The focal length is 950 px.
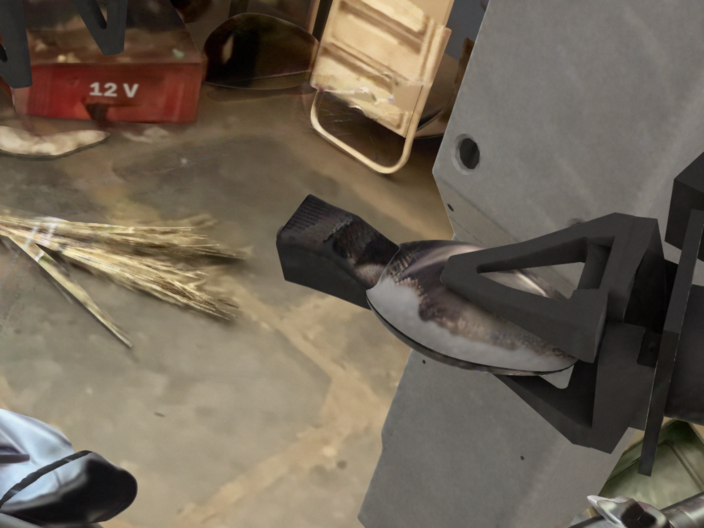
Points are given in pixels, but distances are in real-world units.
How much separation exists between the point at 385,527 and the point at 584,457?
257 mm

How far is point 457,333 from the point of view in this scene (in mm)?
407

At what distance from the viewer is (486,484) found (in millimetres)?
889

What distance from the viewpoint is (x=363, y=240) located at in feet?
1.464

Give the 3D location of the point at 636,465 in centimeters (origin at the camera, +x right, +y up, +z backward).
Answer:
(64.9, -46.0, -216.6)

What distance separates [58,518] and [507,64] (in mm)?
451

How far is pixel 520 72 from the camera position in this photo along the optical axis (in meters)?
0.684

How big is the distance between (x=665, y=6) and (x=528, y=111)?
128mm

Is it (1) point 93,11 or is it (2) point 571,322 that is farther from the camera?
(1) point 93,11

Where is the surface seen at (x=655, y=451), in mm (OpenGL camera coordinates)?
(129, -80, -403)

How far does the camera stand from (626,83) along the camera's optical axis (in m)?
0.619

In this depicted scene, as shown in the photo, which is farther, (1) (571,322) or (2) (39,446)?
(2) (39,446)

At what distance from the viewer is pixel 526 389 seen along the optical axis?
1.393 feet

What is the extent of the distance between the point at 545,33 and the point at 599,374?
0.349 metres

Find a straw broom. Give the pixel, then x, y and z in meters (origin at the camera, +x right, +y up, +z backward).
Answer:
(193, 297), at (-0.399, -0.085, -2.384)

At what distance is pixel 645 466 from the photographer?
0.414 meters

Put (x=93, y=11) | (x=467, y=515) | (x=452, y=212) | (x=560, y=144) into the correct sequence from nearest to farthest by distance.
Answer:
1. (x=93, y=11)
2. (x=560, y=144)
3. (x=452, y=212)
4. (x=467, y=515)

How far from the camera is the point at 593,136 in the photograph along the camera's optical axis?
64.7 centimetres
